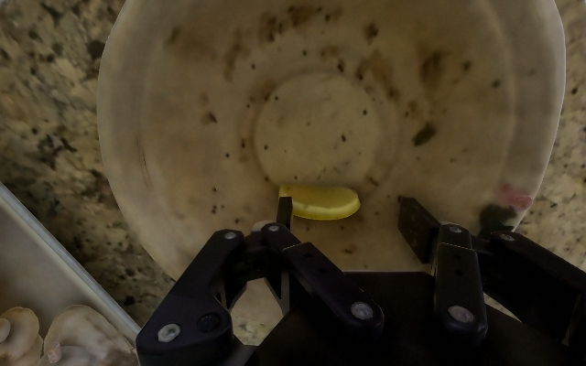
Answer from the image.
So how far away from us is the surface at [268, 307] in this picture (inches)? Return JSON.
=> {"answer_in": 6}
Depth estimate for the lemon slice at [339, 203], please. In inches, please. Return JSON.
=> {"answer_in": 7}
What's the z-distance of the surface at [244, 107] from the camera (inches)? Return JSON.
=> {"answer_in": 7}
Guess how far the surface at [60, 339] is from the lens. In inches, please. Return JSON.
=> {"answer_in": 7}
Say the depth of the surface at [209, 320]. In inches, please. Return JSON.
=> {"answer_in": 3}
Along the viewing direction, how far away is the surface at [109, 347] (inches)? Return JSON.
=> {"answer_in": 7}
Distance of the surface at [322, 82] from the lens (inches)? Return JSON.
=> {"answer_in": 6}
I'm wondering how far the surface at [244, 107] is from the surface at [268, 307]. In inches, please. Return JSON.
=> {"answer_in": 5}
